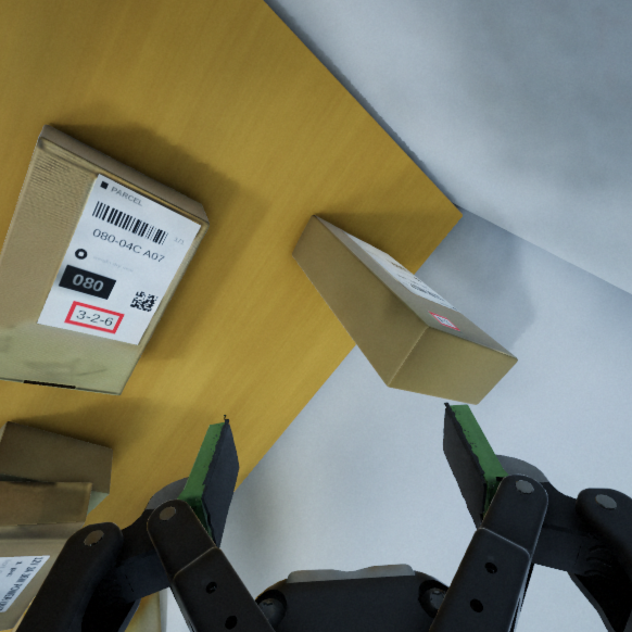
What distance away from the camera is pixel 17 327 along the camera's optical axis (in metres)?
0.288

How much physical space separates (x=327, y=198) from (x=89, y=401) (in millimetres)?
341

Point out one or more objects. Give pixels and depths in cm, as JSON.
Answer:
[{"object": "brown flat box", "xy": [60, 286], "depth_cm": 28.3}]

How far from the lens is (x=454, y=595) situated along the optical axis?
7.3cm

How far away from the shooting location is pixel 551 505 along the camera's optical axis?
9.9 cm

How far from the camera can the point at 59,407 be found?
1.302 ft

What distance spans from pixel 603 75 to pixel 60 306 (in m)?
0.353

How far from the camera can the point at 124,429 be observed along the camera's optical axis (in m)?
0.448

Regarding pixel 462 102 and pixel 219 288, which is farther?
pixel 219 288

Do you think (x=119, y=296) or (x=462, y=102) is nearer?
(x=462, y=102)

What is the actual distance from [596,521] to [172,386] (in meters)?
0.426

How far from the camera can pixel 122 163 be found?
0.961ft

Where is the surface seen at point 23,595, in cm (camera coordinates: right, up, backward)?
(-30.4, -29.1, -38.1)

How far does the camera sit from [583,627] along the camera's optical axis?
0.863ft

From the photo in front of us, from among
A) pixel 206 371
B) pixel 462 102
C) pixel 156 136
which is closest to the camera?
pixel 462 102

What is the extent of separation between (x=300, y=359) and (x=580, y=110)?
1.302ft

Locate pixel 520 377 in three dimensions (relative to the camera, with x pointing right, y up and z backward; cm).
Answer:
(19.9, -6.0, -35.2)

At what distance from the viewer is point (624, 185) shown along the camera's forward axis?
0.177 m
